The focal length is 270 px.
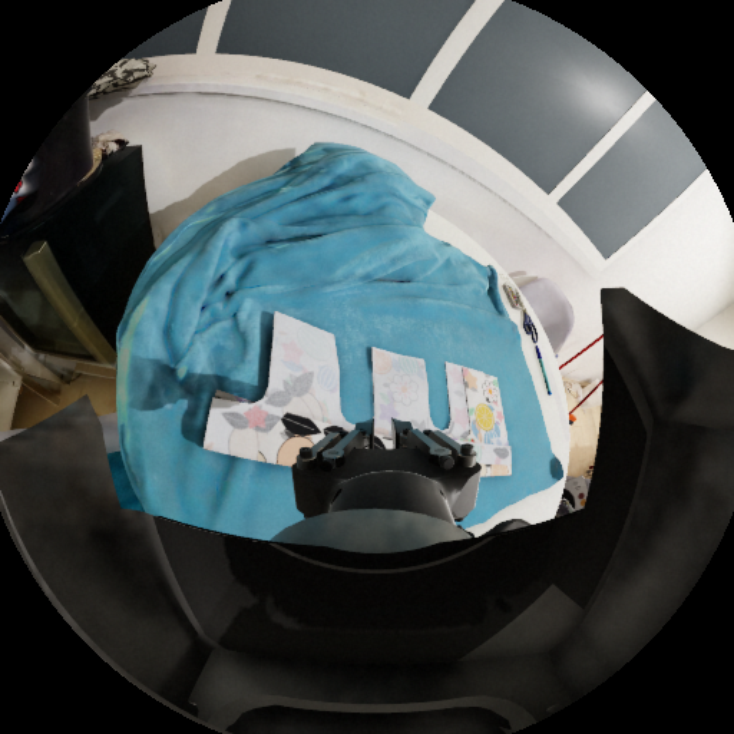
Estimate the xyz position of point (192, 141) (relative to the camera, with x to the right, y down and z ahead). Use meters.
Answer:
(-0.468, -0.607, 0.441)

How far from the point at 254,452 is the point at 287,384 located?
85mm

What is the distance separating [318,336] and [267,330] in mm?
71

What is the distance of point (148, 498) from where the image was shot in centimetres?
19.4

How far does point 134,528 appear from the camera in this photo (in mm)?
13

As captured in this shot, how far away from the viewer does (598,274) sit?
905 mm

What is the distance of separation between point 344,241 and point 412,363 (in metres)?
0.210

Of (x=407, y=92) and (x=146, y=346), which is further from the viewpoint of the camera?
(x=407, y=92)

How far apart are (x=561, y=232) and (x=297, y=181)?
0.932m

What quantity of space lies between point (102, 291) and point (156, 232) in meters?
0.379

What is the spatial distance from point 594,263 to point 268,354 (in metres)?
1.333

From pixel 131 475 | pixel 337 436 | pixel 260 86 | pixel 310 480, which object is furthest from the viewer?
pixel 260 86

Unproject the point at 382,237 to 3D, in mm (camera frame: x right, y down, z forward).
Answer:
(23, -199, 384)

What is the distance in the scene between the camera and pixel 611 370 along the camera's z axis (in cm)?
1.2

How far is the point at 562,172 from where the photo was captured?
0.534 m

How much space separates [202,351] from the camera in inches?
10.72

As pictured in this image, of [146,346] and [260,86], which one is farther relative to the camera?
[260,86]

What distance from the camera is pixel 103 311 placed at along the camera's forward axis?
1.535 feet

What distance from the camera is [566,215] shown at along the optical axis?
0.674 meters

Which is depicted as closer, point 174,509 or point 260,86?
point 174,509

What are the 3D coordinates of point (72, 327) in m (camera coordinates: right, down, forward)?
(-0.693, -0.093, 0.362)

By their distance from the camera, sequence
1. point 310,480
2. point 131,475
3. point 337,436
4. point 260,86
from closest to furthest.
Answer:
point 310,480
point 337,436
point 131,475
point 260,86

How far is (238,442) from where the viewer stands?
250mm
